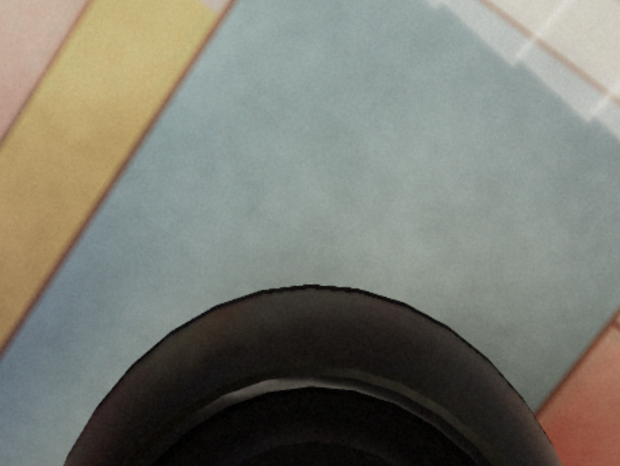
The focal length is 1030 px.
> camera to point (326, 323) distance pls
2.7 inches
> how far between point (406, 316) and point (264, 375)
0.4 inches
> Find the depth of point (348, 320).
2.7 inches
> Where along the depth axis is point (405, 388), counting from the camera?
2.6 inches
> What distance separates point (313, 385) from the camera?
2.6 inches
